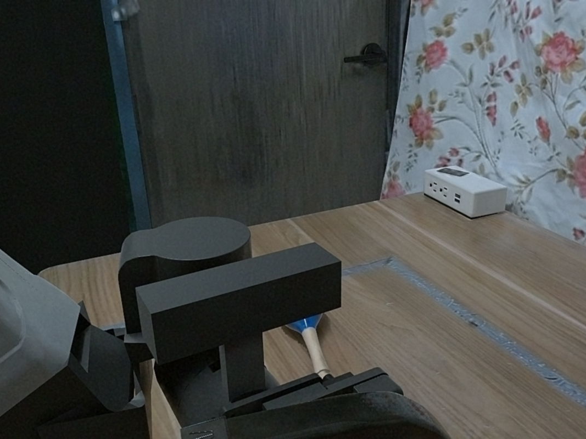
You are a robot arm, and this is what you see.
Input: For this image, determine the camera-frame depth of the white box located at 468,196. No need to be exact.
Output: 94 cm
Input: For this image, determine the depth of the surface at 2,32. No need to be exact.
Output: 172 cm
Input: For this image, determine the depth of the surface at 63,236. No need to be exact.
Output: 199 cm
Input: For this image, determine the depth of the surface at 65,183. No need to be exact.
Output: 193 cm
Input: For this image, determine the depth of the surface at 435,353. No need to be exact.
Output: 62 cm
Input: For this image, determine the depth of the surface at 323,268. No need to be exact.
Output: 27 cm
